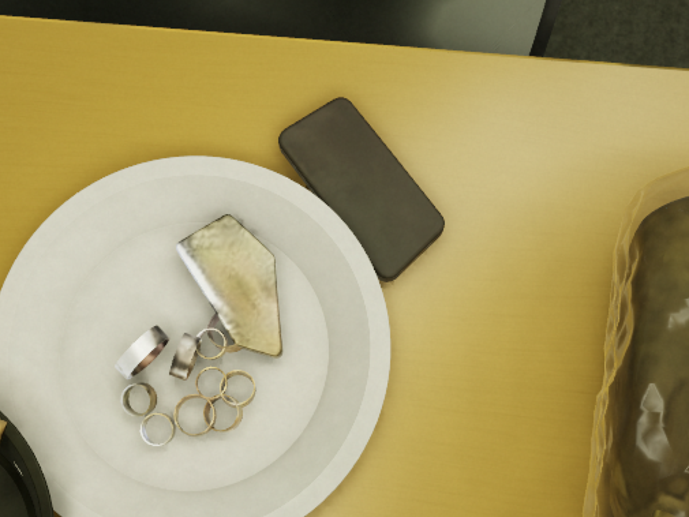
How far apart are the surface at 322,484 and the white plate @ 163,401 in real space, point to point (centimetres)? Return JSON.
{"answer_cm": 10.7}

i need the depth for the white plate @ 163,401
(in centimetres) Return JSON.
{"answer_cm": 58.1}

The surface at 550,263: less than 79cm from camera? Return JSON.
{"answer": true}

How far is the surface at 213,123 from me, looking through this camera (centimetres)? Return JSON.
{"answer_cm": 62.2}

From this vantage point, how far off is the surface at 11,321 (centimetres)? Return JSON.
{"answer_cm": 57.1}

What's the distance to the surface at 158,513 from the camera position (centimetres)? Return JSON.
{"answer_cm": 55.5}

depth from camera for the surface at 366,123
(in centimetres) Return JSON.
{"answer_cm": 60.6}

